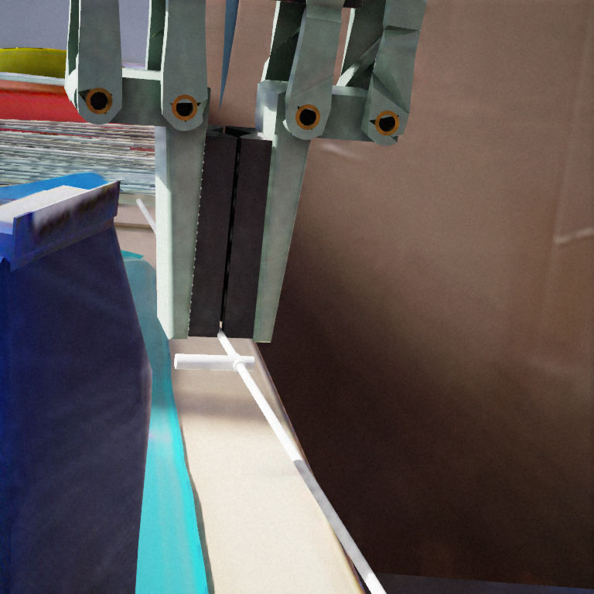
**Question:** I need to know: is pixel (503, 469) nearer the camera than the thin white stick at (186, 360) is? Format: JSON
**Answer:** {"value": false}

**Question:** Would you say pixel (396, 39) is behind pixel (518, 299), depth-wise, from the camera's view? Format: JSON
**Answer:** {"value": false}

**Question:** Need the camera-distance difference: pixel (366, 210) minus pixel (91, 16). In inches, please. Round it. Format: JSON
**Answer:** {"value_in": 25}

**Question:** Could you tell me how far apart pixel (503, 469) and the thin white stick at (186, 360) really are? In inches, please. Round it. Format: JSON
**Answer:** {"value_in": 26}

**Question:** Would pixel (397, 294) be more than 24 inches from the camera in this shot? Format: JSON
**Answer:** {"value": true}

